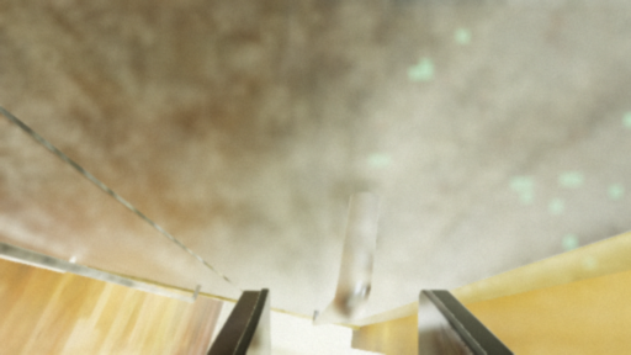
Input: How should the jaws travel relative to themselves to get to the point at (49, 146)?
(a) 0.107 metres left; 0.049 metres up; 0.037 metres forward
(b) 0.107 metres left; 0.049 metres down; 0.037 metres forward
(c) 0.107 metres right; 0.049 metres down; 0.037 metres forward
(d) 0.107 metres right; 0.049 metres up; 0.037 metres forward
Output: (a)
Input: How far past the fingertips, in the pointing direction, is the point at (0, 107)?
Output: 0.018 metres
Input: Is the gripper going to be short of the point at (79, 213) even after moving 0.06 metres in the direction it points?
(a) Yes
(b) No
Output: (a)
Input: Gripper-frame vertical error to the point at (79, 213)?
Output: 0.010 metres up
Input: How far should the hand move laterally to line up with the point at (0, 107)?
(a) 0.106 metres right
(b) 0.106 metres left
Output: (b)
Input: L/R offset to the point at (79, 213) from the tips?
(a) 0.165 metres left
(b) 0.165 metres right
Output: (a)
